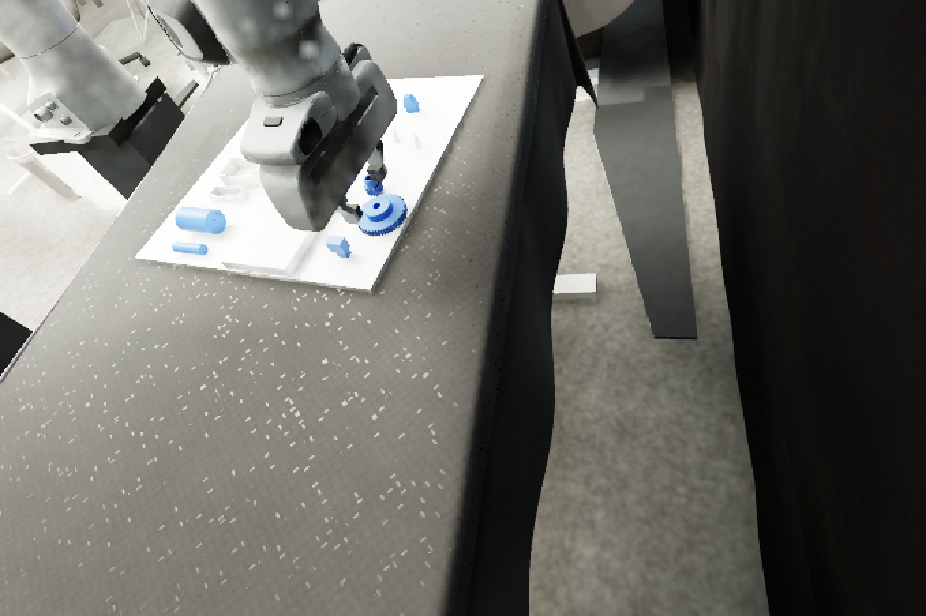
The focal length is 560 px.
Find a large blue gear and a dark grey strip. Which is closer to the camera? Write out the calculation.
Large blue gear: pixel (390, 210), depth ≈ 65.1 cm
Dark grey strip: pixel (632, 40), depth ≈ 213.1 cm
Depths: 65.1 < 213.1
Answer: large blue gear
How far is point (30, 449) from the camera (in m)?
0.610
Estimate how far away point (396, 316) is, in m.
0.581
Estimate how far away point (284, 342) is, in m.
0.602
